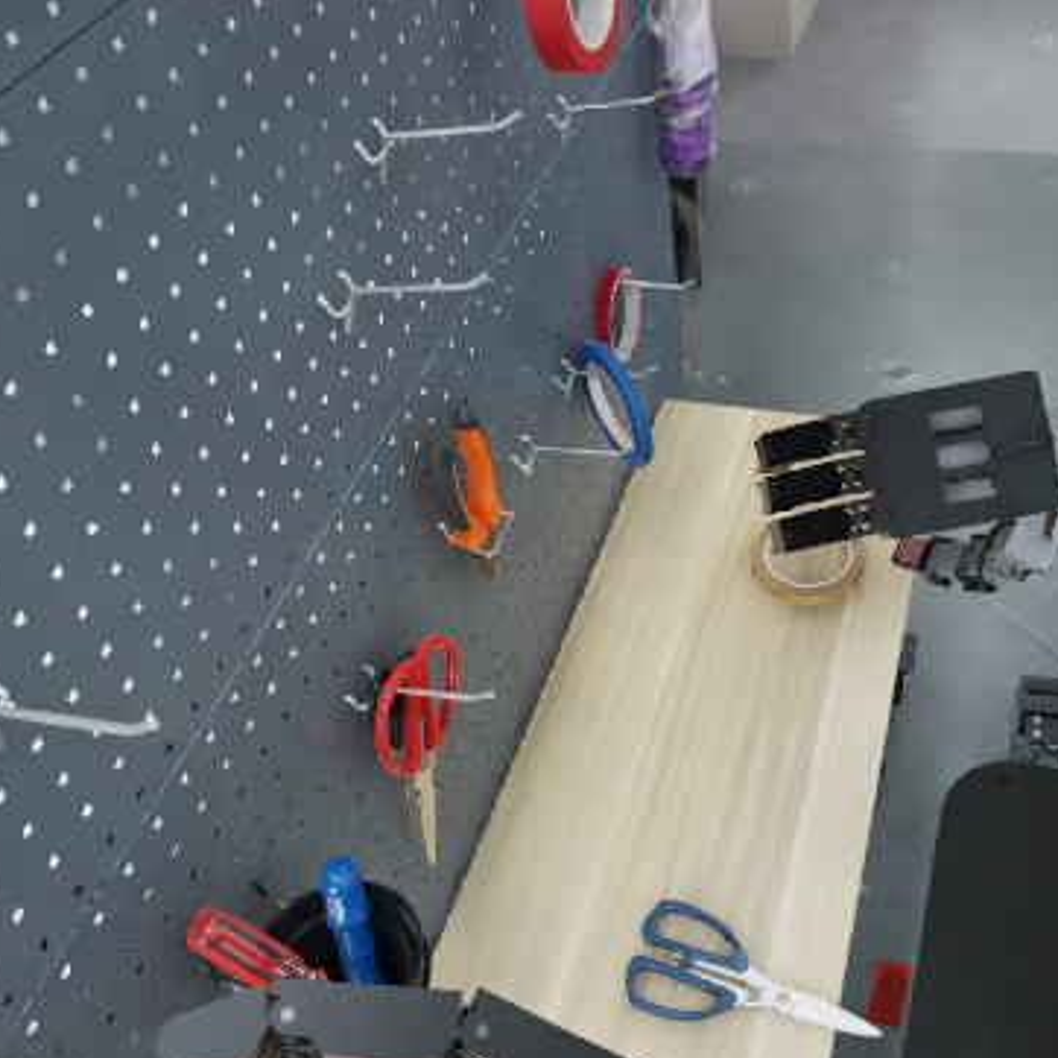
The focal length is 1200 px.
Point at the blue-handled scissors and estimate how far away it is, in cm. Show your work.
Position in the image: (802, 1009)
Edges: (677, 961), (879, 1029)
Size in the image = √((879 − 677)² + (1029 − 961)²) = 213 px
Real size ≈ 14.6 cm
Depth = focal length × real size ÷ size in the image = 1200 × 14.6 ÷ 213 = 82.3 cm
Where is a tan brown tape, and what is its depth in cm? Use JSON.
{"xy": [811, 591], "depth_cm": 110.6}
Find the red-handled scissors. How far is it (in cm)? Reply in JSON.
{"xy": [419, 775], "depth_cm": 78.3}
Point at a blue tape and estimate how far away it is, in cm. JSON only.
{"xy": [618, 439], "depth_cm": 105.6}
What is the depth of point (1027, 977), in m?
1.05
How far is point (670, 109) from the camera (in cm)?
111.5
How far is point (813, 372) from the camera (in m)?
2.32
